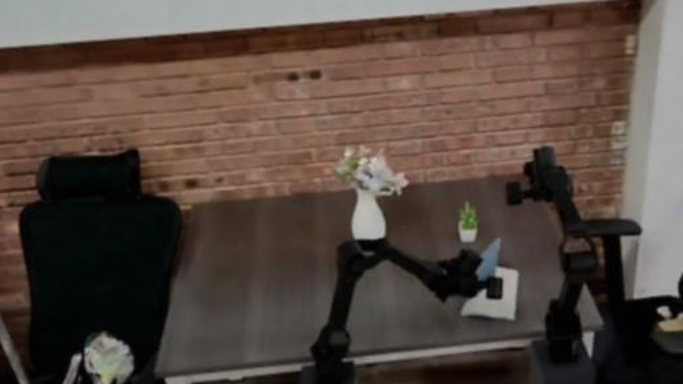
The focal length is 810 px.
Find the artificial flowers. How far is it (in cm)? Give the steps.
Pixel: (358, 176)
Endpoints: (361, 189), (383, 150)
Span in pixels = √((383 - 361)² + (189 - 150)²) = 45 px
Physical span ≈ 14.7 cm
Depth = focal length · physical span / span in pixels = 810 · 14.7 / 45 = 264.6 cm
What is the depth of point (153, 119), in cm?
269.1
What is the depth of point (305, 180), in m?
2.879
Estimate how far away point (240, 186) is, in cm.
285.7
